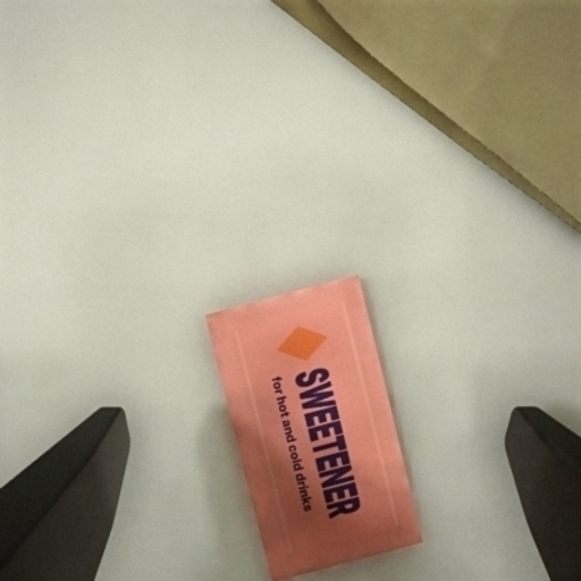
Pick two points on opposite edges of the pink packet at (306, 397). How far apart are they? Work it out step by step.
Physical span ≈ 6.2 cm
Edges: (281, 295), (348, 561)
Span in pixels = √((348 - 281)² + (561 - 295)²) = 274 px
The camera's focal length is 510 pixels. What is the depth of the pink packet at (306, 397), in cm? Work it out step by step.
Depth = focal length × physical span / span in pixels = 510 × 6.2 / 274 = 11.5 cm
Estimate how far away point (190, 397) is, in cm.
11.9
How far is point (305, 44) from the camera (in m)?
0.12
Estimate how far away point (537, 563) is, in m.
0.12
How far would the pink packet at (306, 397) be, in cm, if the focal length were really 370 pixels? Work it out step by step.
Depth = focal length × physical span / span in pixels = 370 × 6.2 / 274 = 8.4 cm
